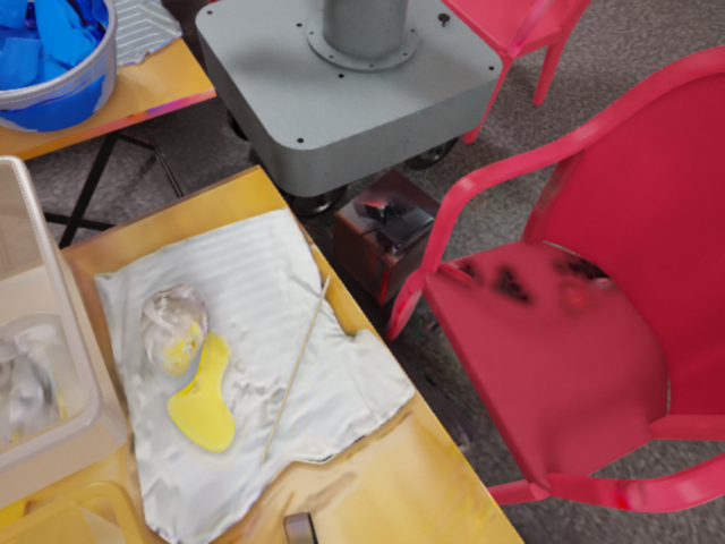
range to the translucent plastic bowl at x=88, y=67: 20.5 in
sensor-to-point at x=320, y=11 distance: 40.2 in
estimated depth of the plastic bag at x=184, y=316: 19.6 in
